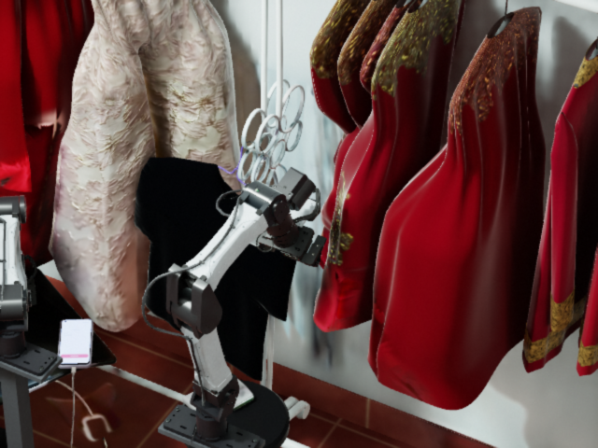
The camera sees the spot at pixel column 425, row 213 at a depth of 3.98 m.
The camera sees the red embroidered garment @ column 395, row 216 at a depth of 4.03 m.
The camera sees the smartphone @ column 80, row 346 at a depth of 4.71 m.
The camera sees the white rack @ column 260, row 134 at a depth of 4.34 m.
